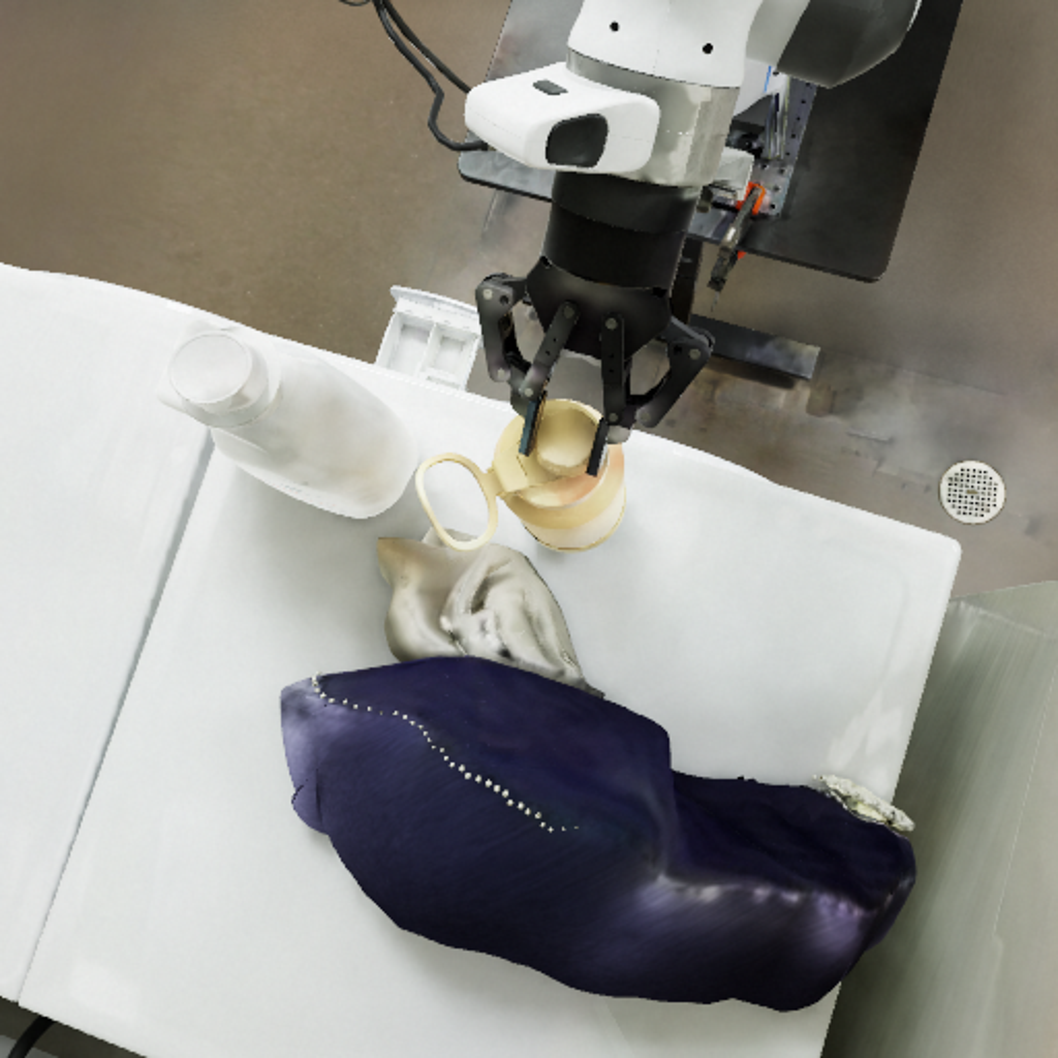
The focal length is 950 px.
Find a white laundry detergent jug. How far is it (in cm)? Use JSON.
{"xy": [298, 412], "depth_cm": 66.7}
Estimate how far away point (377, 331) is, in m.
2.101
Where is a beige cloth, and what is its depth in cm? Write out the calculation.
Position in the image: (449, 592)
Endpoints: (483, 656), (504, 545)
Apparent span = √((504 − 483)² + (656 − 545)²) = 113 px
Real span ≈ 10.2 cm
Distance from the camera = focal length × real span ÷ apparent span = 950 × 10.2 ÷ 113 = 85.8 cm
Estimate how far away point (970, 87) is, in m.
2.046
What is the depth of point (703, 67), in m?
0.434
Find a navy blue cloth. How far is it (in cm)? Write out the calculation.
Position in the image: (556, 860)
Endpoints: (283, 739), (879, 942)
Apparent span = √((879 − 283)² + (942 − 739)²) = 630 px
Real span ≈ 49.4 cm
Distance from the camera = focal length × real span ÷ apparent span = 950 × 49.4 ÷ 630 = 74.5 cm
